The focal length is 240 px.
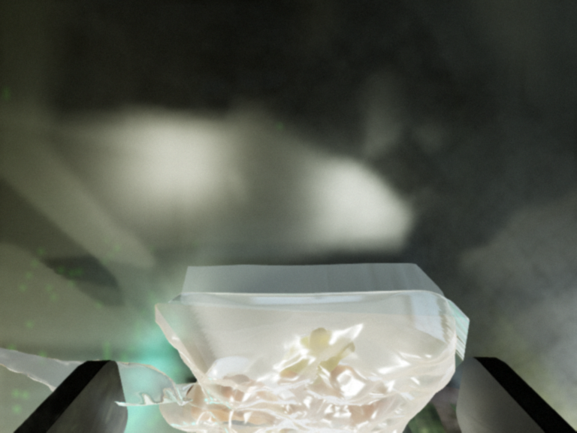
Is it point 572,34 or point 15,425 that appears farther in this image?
point 15,425

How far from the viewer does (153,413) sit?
13.4cm

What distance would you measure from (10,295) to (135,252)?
0.158 feet

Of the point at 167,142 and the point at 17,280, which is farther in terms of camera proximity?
the point at 17,280

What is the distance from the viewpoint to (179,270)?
65 mm

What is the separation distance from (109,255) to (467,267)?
3.62 inches

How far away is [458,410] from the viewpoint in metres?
0.063

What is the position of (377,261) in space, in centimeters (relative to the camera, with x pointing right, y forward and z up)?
(2.3, 6.2, -1.2)

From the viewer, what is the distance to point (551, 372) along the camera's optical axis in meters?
0.098

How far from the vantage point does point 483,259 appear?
2.41 inches

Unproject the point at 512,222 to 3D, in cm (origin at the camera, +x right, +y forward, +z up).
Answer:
(5.0, 5.4, -0.1)

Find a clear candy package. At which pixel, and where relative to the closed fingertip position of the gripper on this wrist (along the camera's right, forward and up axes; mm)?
(354, 322), offset (13, -23, 18)

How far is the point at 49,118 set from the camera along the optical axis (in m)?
0.042

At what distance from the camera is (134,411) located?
0.133m

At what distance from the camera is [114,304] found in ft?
0.244

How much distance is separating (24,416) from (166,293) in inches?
6.46

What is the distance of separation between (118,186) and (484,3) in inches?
2.66

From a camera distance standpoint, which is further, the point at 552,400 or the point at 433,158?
the point at 552,400
